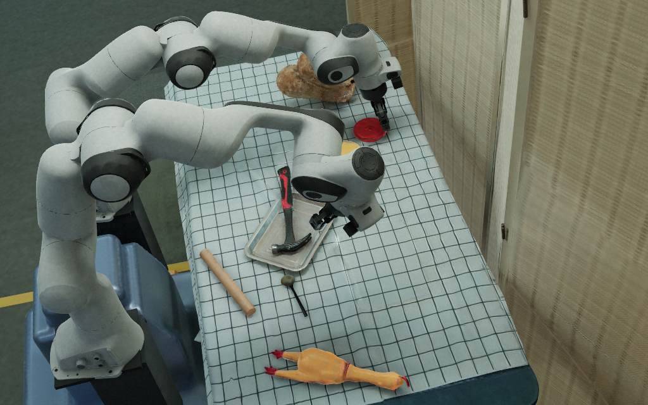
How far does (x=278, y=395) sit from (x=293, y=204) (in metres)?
0.57

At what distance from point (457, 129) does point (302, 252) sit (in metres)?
0.77

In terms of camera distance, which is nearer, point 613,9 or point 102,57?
point 613,9

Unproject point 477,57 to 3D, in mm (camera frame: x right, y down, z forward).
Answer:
(430, -405, 2237)

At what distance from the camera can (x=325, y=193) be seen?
1550mm

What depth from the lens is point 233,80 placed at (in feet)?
8.38

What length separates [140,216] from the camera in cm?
230.0

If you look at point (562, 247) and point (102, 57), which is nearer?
point (562, 247)

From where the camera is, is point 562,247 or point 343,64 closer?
point 562,247

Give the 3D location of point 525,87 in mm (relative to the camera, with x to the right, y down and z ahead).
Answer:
(392, -225, 1554)

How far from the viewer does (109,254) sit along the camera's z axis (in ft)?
6.80

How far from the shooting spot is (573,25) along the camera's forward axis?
1391 millimetres

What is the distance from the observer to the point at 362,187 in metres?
1.54

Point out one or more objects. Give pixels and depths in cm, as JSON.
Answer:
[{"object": "red round disc", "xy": [370, 130], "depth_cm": 231.4}, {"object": "orange rubber chicken", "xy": [310, 364], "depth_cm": 176.1}, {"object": "brown wooden stick", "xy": [206, 254], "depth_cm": 204.6}]

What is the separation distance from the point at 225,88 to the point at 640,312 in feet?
4.68

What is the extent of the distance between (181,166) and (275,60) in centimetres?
51.0

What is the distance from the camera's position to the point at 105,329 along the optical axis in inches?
70.26

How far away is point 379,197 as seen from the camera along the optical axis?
7.046 feet
